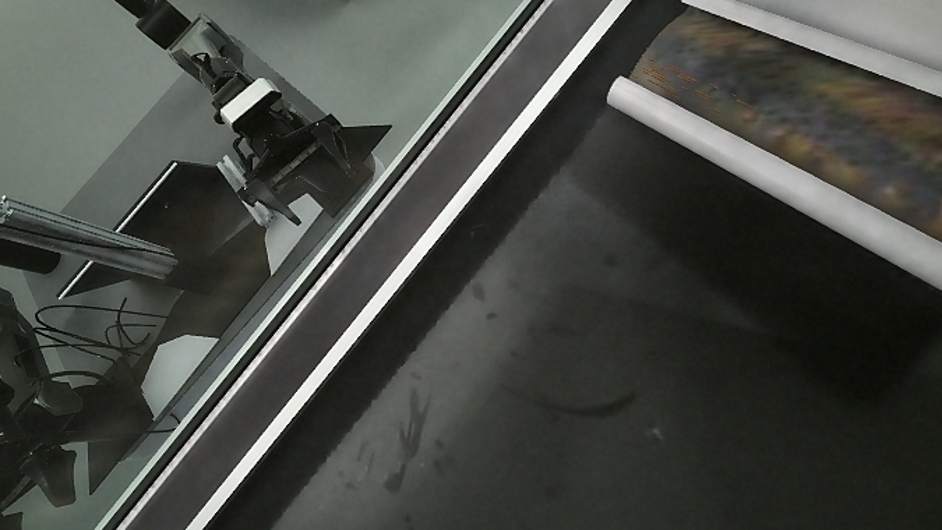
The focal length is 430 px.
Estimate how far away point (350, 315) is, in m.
0.513
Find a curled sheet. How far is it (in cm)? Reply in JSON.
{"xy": [925, 137], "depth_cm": 43.9}
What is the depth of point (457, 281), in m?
0.574
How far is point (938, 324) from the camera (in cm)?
41.2
